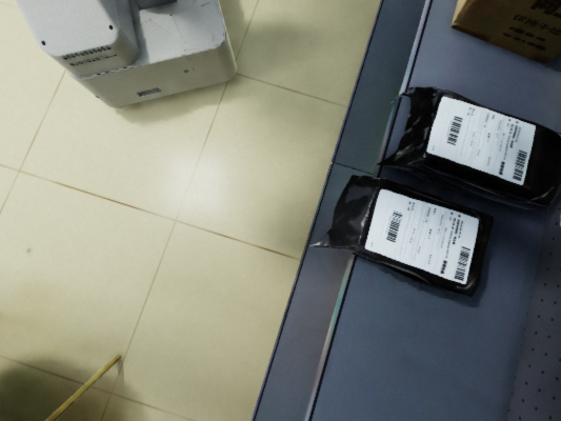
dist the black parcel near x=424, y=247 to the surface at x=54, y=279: 123.5 cm
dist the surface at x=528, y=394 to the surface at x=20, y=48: 184.0 cm
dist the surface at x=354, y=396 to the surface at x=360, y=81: 91.9 cm
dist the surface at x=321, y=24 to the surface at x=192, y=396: 144.6 cm
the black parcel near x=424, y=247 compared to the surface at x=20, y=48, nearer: the black parcel near x=424, y=247
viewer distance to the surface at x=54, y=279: 115.8 cm
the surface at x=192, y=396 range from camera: 108.0 cm
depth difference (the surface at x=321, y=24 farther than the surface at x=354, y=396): 78.6 cm
